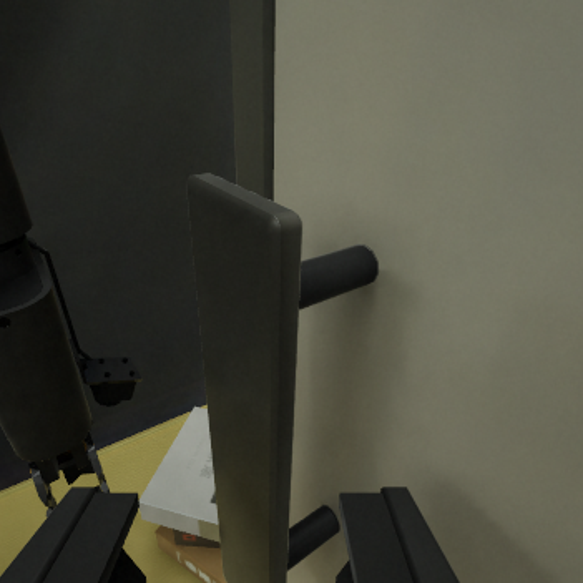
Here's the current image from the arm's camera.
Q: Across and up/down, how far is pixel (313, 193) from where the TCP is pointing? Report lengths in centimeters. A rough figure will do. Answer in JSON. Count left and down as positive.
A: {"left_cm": -2, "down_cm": -6}
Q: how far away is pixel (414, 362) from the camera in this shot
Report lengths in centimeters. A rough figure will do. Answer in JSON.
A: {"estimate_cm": 9}
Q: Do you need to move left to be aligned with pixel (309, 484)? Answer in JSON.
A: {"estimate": false}
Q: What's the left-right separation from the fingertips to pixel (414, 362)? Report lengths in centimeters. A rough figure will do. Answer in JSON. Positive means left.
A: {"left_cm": -4}
